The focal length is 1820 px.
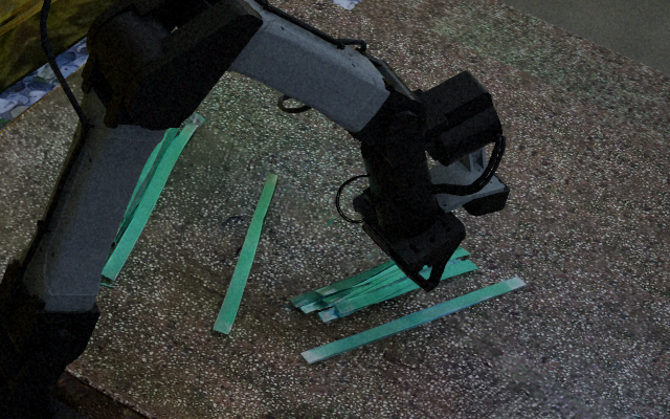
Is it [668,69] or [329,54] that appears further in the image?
[668,69]

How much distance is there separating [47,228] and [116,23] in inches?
7.48

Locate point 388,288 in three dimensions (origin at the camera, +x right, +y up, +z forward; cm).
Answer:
(5.5, -8.1, 186.8)

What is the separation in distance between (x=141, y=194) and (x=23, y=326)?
1.346 ft

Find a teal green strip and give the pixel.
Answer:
(397,327)

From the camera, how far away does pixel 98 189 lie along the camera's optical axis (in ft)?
4.846

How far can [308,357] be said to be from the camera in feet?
5.814

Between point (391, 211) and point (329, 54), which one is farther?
point (391, 211)

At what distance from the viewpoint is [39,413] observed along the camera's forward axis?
5.255 feet

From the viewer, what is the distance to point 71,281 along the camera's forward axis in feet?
4.994

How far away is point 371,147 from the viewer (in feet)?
5.389

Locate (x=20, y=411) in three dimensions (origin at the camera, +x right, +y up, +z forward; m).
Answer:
(-0.274, -0.176, 1.586)

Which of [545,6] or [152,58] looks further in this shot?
[545,6]

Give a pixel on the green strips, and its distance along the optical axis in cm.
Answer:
(363,279), 187.2 cm

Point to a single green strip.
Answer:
(231, 295)

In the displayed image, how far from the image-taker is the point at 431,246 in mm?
1698

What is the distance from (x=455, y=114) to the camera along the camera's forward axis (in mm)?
1638

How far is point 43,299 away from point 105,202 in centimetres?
10.2

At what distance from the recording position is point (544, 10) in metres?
3.364

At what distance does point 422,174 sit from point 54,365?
0.373 m
